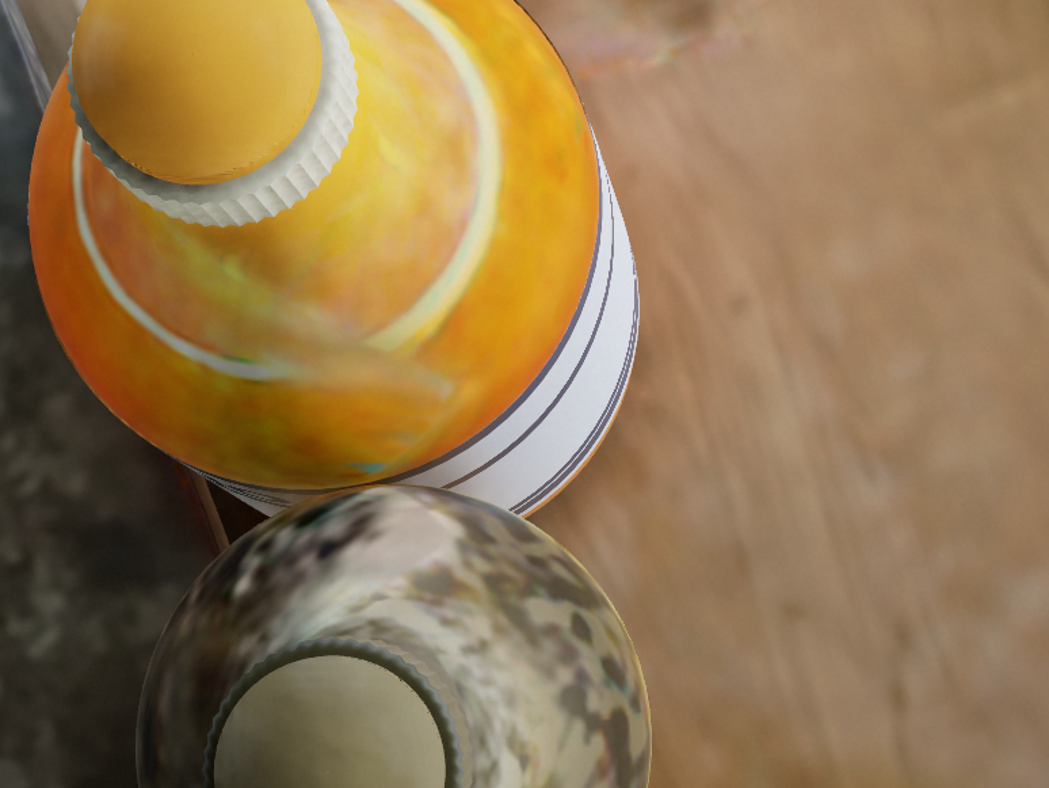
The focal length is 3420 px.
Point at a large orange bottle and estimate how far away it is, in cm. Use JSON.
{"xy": [442, 276], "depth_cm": 40.5}
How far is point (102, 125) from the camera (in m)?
0.355
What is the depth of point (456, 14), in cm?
41.6
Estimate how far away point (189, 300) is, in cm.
40.1
